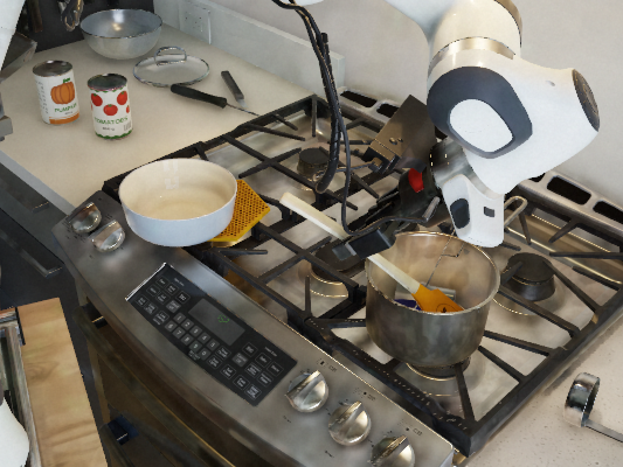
please estimate depth for pixel (47, 116)
Answer in mm. Return JSON.
Answer: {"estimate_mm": 1565}
please estimate depth for the round container at (196, 214)
Answer in mm. Return JSON.
Answer: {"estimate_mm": 1232}
please estimate depth for the long handled utensil at (579, 403)
Answer in mm. Return JSON.
Answer: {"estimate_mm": 928}
please estimate depth for the range knob at (307, 392)
Answer in mm. Return JSON.
Answer: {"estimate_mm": 957}
